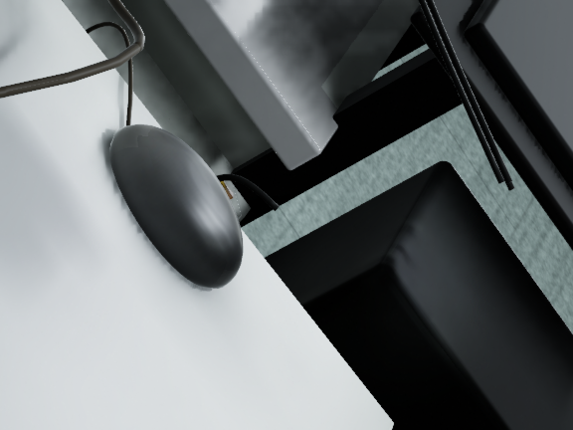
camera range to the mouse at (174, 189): 1.4 metres
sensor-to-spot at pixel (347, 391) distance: 1.6 metres
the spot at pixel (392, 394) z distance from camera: 1.8 metres
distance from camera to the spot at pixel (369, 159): 3.3 metres
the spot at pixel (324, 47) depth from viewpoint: 1.9 metres
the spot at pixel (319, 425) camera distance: 1.5 metres
